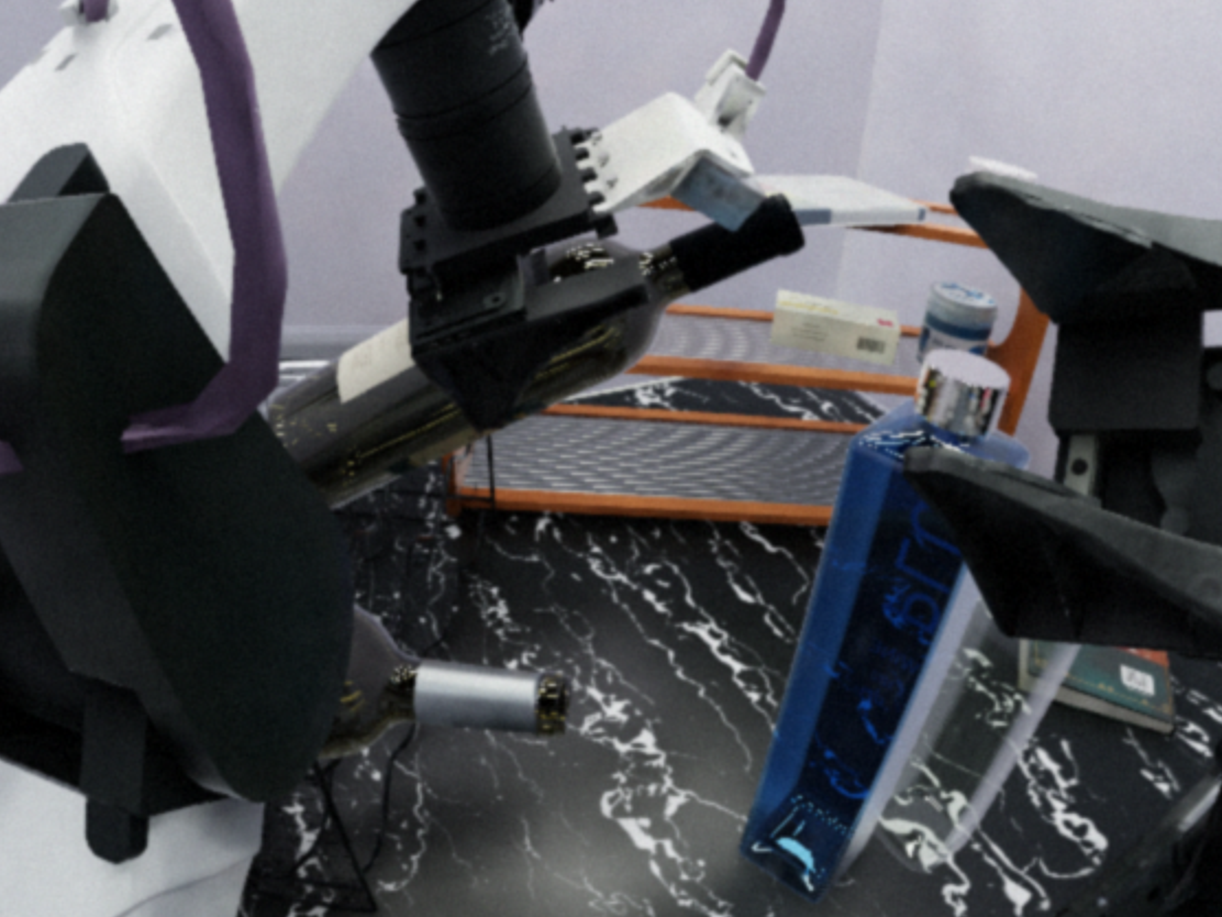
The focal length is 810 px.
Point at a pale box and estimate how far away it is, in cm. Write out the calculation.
Pixel: (816, 326)
Opposite edges: (774, 316), (898, 338)
Size in the image = √((898 - 774)² + (338 - 316)²) = 126 px
Actual size ≈ 11.0 cm
Depth = focal length × actual size / size in the image = 810 × 11.0 / 126 = 70.7 cm
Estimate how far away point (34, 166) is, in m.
0.083
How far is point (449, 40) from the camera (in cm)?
24.6
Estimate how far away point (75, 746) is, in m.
0.142
